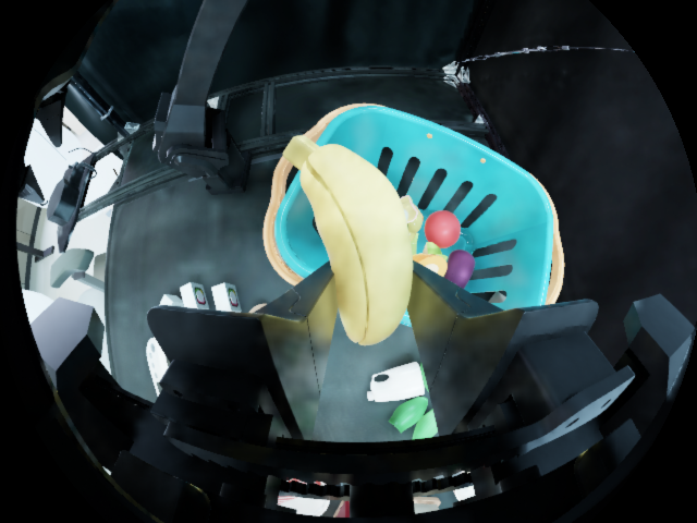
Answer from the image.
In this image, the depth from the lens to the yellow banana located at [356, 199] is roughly 2.8 inches.
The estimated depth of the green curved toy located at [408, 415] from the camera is 10.0 inches.
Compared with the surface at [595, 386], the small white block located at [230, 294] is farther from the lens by 9.9 inches.
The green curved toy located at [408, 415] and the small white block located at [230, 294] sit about 10.5 inches from each other.
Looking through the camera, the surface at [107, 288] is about 11.5 inches away.
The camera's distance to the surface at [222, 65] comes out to 13.2 inches.
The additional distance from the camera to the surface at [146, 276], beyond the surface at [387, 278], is 8.5 inches.
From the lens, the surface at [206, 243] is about 12.2 inches away.
